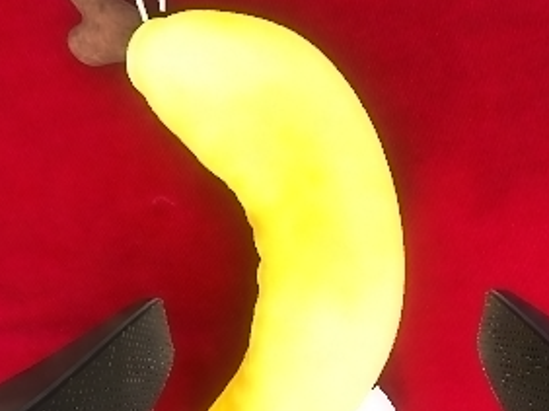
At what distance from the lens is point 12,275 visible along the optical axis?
0.595ft

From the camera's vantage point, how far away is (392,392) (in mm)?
164

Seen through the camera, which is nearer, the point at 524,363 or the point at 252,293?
the point at 524,363

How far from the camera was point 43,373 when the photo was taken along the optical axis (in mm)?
83

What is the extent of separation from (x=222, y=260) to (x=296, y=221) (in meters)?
0.07

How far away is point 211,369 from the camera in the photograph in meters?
0.17

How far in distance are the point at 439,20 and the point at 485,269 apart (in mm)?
98

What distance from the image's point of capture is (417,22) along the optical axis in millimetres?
143

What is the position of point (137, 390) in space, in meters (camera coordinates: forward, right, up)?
(0.102, -0.031, -0.046)

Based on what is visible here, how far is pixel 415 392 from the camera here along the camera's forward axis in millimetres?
162

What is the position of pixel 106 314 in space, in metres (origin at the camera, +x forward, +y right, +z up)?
(0.178, -0.063, -0.046)

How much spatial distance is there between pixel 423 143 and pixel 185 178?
0.300 ft

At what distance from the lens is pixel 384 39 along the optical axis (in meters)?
0.15

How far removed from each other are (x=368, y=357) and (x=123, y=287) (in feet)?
0.34

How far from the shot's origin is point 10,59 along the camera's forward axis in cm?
16.9
